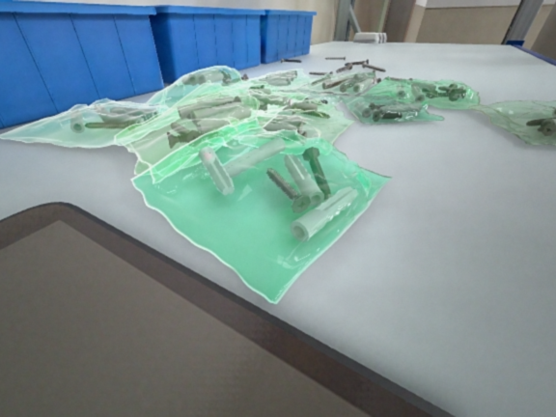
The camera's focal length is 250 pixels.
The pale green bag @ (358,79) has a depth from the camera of 19.8 cm.
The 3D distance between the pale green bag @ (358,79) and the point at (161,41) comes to 16.3 cm.
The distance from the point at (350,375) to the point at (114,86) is 21.6 cm.
